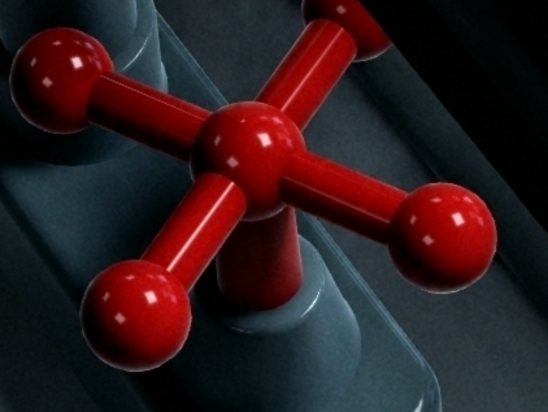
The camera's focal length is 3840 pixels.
- What distance is the surface at (x=225, y=154) from the camera at?
1) 20 cm
2) 14 cm
3) 42 cm
4) 29 cm
- 3) 42 cm
- is the camera less than 80 cm away from the surface at (x=182, y=338)
1) No
2) Yes
- 2) Yes
- how far between the surface at (x=500, y=157) and the red faucet handle at pixel (x=248, y=180)
1) 47 cm
2) 22 cm
- 2) 22 cm
- What is the depth value of the red faucet handle at pixel (x=248, y=180)?
1) 42 cm
2) 77 cm
- 1) 42 cm
- i need the depth for the surface at (x=70, y=14)
1) 27 cm
2) 45 cm
- 2) 45 cm
- does the camera sit more than 30 cm from the surface at (x=274, y=289)
1) Yes
2) No
- 1) Yes
